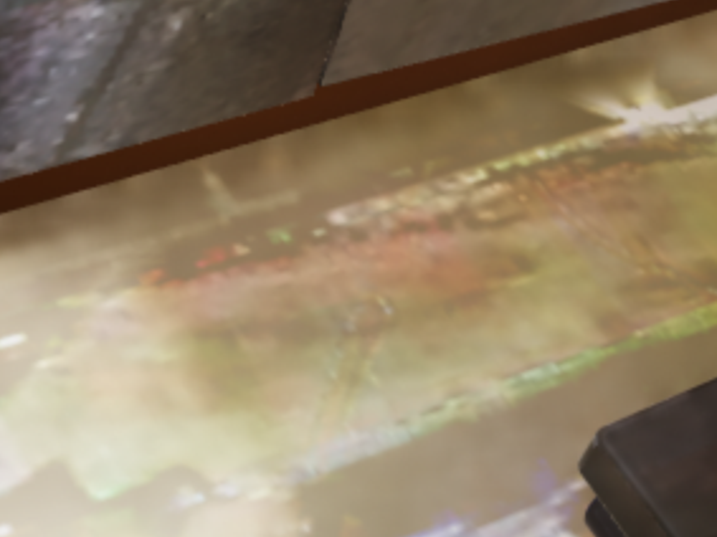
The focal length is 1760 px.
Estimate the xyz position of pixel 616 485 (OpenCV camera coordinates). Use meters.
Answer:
(0.116, 0.098, 0.823)

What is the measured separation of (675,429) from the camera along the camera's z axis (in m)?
0.84

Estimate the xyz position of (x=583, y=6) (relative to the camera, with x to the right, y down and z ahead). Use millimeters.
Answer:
(118, -139, 953)

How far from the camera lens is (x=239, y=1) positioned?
0.79m

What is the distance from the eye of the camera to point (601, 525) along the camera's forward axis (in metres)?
0.88

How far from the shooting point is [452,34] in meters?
0.91

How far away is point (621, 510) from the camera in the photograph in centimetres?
82.5

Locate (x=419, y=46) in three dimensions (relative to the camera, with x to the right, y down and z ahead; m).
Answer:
(0.030, -0.112, 0.902)

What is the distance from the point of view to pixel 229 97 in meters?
0.84

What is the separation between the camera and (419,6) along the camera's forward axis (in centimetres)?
87.3

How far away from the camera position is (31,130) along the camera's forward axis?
776mm

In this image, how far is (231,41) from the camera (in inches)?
31.73
